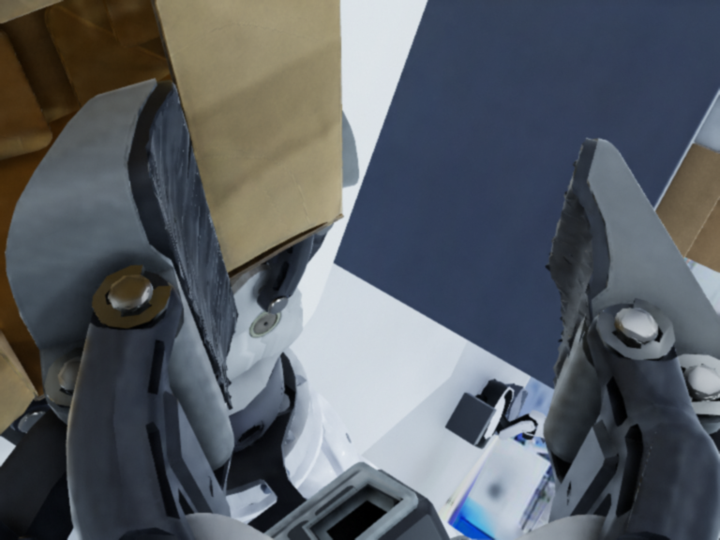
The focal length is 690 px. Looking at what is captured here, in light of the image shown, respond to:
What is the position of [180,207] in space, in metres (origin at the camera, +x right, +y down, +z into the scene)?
(-0.027, -0.009, 0.103)

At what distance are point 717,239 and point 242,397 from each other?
1.233 m

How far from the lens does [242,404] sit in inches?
9.42

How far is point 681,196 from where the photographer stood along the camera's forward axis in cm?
113.6

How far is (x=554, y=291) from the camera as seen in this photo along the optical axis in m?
1.166

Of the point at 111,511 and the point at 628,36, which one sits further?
the point at 628,36

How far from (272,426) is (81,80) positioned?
147 mm

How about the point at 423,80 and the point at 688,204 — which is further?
the point at 423,80

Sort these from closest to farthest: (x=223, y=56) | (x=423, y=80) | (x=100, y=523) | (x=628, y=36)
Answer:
(x=100, y=523) → (x=223, y=56) → (x=628, y=36) → (x=423, y=80)

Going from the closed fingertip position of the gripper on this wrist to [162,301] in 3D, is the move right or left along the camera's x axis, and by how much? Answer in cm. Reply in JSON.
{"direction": "left", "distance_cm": 2.7}

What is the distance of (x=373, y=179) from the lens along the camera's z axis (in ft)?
4.231

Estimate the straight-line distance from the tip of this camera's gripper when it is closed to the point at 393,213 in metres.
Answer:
1.156

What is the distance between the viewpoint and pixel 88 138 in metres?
0.089

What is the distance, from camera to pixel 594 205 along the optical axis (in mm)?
107

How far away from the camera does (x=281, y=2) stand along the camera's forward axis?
4.59 inches

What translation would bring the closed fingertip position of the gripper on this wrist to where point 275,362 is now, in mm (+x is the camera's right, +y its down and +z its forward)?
(-35, 56, 119)

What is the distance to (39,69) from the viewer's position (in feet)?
0.592

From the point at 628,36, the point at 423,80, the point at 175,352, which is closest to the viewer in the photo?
the point at 175,352

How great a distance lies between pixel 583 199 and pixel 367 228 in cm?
120.6

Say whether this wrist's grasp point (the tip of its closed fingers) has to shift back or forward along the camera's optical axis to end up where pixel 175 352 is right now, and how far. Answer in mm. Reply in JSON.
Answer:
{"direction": "back", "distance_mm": 45}

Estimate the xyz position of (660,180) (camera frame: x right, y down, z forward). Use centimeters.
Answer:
(46.4, -13.8, 106.5)

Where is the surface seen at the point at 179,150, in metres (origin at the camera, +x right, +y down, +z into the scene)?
(-0.026, -0.017, 0.100)

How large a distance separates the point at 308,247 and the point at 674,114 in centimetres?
99.8

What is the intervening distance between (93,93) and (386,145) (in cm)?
110.2

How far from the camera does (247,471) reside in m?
0.258
